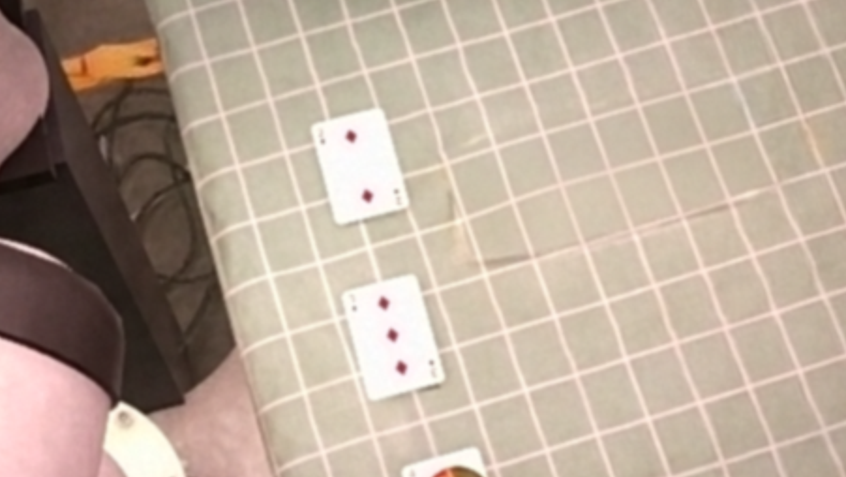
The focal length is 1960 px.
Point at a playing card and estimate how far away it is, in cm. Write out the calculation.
Position in the image: (385, 352)
Endpoints: (379, 283), (407, 390)
Apparent size = sqrt((407 - 379)^2 + (390 - 283)^2) = 111 px
Actual size: about 8.5 cm
Distance = focal length * actual size / apparent size = 1960 * 8.5 / 111 = 150.1 cm
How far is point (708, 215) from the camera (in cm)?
146.7
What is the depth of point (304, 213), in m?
1.48
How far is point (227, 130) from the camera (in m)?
1.51
